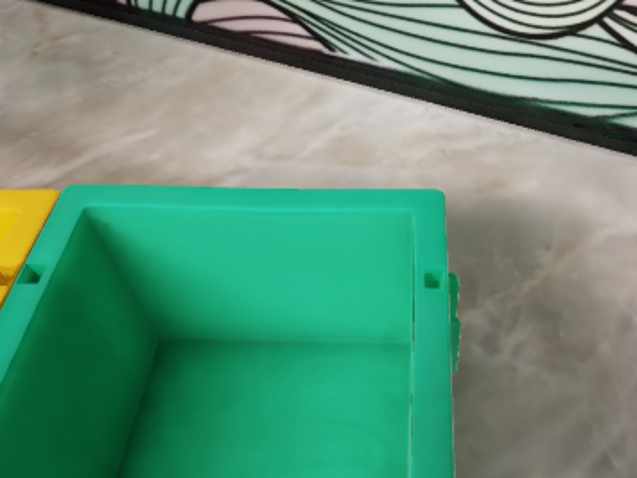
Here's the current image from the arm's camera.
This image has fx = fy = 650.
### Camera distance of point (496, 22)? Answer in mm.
around 343 mm

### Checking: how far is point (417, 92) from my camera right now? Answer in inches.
around 14.5 in

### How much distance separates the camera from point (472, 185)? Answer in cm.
around 30.2 cm

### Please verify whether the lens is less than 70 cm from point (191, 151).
yes

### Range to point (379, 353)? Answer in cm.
around 25.1 cm

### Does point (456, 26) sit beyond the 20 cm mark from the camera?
yes

